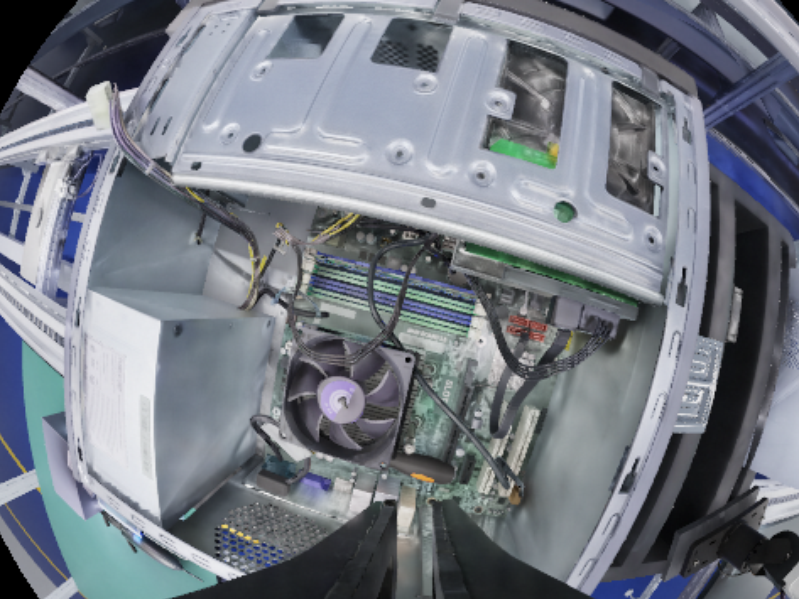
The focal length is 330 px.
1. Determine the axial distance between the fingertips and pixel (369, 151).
79 mm
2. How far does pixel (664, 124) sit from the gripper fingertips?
233 mm
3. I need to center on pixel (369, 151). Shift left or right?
left
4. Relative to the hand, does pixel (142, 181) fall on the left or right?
left
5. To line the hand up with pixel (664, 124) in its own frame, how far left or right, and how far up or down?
146 mm to the right, 159 mm up
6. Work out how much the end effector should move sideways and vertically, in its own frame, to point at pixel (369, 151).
24 mm to the left, 117 mm up
